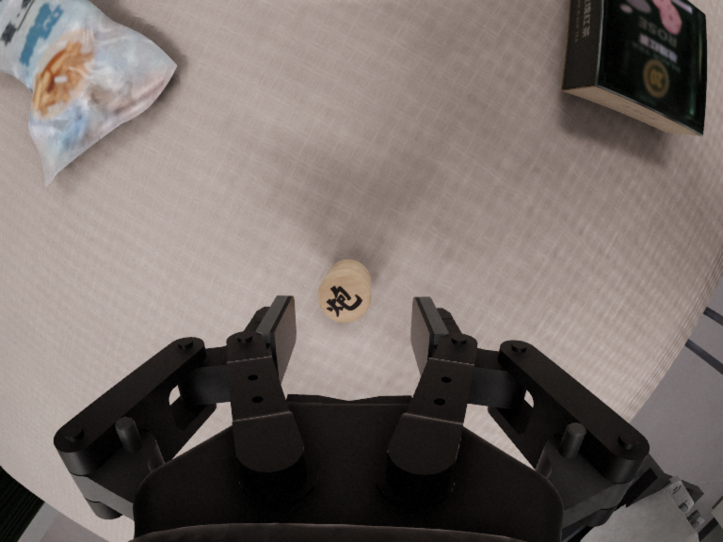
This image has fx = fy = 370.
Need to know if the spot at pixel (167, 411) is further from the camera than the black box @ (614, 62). no
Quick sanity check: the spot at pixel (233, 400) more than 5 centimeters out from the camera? yes
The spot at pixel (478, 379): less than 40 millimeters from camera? no
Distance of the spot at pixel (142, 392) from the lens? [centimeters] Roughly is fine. 8 centimeters
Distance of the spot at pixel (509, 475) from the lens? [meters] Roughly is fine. 0.06 meters
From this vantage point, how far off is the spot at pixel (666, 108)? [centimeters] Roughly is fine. 14 centimeters
